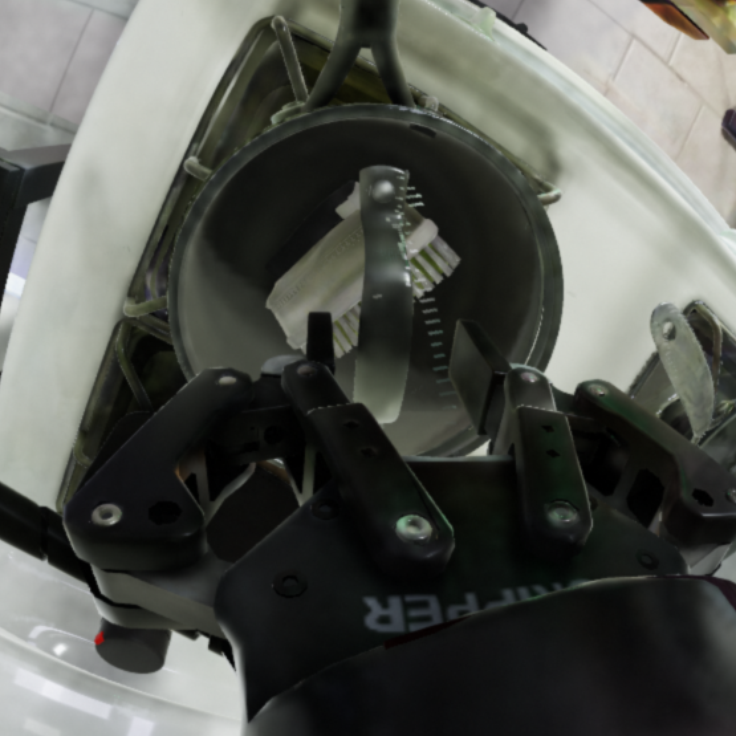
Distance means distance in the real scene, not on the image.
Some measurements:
Input: What's the as-the-crow-flies distance from the point at (581,142) to the point at (728,257)?
Output: 17.6 centimeters
Input: Compute the depth of the stove grate located at (142,312) in camera coordinates.
Output: 28.8 centimeters
Input: What is the true 3D distance from the point at (98,114) to the stove grate located at (142,312)?
Output: 12.5 centimeters
Input: Say the depth of the point at (728,257).
Output: 35.6 centimeters
Input: i need the depth for the point at (581,142)
Output: 30.9 centimeters
Input: distance from camera to the point at (98,114)?
Output: 25.2 centimeters
Input: The point at (601,391): less than 8 centimeters from camera? Answer yes or no.
Output: no
Input: Looking at this photo, is the point at (59,31) or the point at (566,341) farther from where the picture was taken?
Output: the point at (59,31)
